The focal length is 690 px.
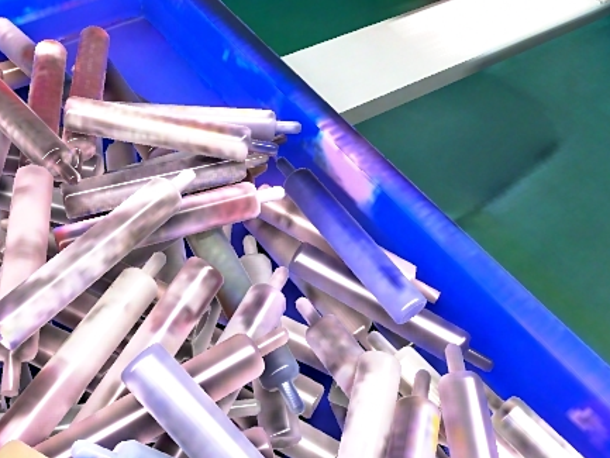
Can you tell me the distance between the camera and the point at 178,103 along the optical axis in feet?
0.87

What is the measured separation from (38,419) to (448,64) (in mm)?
236

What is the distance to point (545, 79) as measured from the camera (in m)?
0.33

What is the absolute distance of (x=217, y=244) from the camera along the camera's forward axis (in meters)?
0.19

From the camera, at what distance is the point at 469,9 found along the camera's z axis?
0.34m

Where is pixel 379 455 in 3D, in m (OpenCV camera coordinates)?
(0.016, 0.050, 0.153)

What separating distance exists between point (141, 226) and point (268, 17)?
194mm

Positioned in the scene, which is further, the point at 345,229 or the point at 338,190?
the point at 338,190

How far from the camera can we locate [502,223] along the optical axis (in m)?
0.27

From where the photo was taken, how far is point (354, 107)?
28.6 centimetres

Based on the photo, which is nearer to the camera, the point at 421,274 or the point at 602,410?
the point at 602,410

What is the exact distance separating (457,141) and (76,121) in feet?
0.54

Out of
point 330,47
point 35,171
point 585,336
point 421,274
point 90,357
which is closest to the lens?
point 90,357

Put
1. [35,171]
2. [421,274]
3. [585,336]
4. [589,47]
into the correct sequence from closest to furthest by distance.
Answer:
[35,171] < [421,274] < [585,336] < [589,47]

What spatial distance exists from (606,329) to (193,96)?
0.568 feet

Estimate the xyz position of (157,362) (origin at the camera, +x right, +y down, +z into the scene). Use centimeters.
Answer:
(-2.9, 2.6, 13.4)

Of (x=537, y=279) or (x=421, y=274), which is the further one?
(x=537, y=279)

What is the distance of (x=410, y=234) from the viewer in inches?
8.62

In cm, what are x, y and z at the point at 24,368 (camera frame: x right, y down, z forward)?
(-7.8, 3.9, 18.6)

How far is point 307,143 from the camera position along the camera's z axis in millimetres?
241

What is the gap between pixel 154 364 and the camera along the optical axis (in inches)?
5.25

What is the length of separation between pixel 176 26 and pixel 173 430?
0.19 meters

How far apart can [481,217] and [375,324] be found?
0.08 meters
